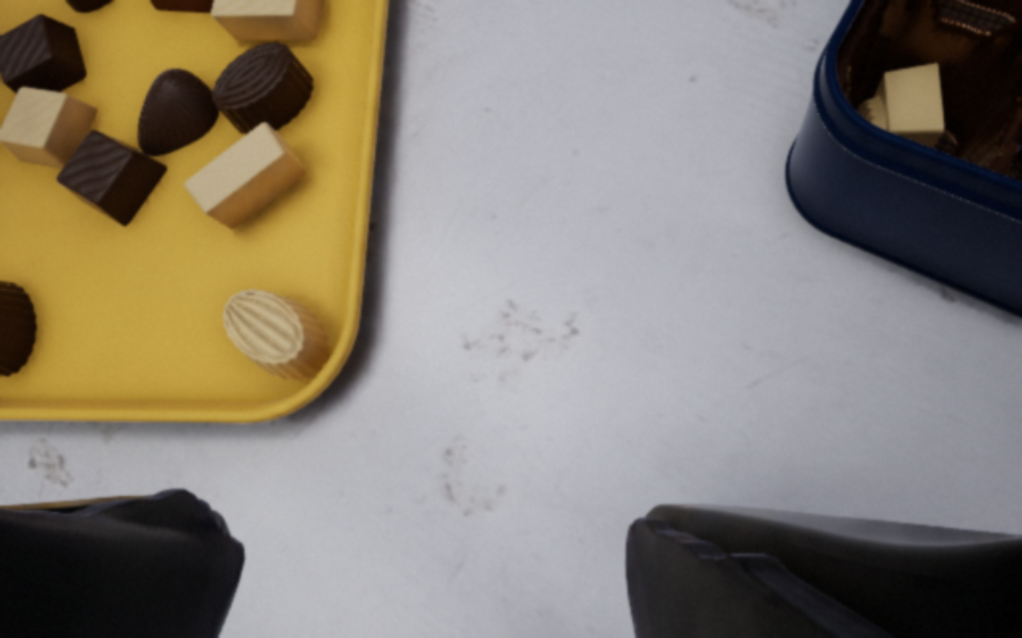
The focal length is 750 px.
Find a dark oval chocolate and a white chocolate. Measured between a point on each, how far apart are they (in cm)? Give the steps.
Dark oval chocolate: pixel (257, 85), depth ≈ 26.3 cm
White chocolate: pixel (291, 337), depth ≈ 23.6 cm
Offset across the image ≈ 9.0 cm
Depth offset = 26.3 − 23.6 = 2.7 cm
Distance = √(offset across the image² + depth offset²) = √(9.0² + 2.7²) = 9.4 cm
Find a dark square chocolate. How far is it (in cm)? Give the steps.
Position in the image: (104, 174)
Edge pixels: (89, 205), (130, 146)
Apparent size = √((130 − 89)² + (205 − 146)²) = 72 px
True size ≈ 2.6 cm
Distance from the camera = focal length × true size / apparent size = 750 × 2.6 / 72 = 27.1 cm
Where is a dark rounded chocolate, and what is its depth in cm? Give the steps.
Position in the image: (174, 112)
Edge pixels: (139, 148), (204, 82)
Apparent size = √((204 − 139)² + (148 − 82)²) = 93 px
True size ≈ 3.6 cm
Distance from the camera = focal length × true size / apparent size = 750 × 3.6 / 93 = 29.0 cm
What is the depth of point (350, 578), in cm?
23.4
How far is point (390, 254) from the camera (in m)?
0.260
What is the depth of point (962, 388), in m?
0.212
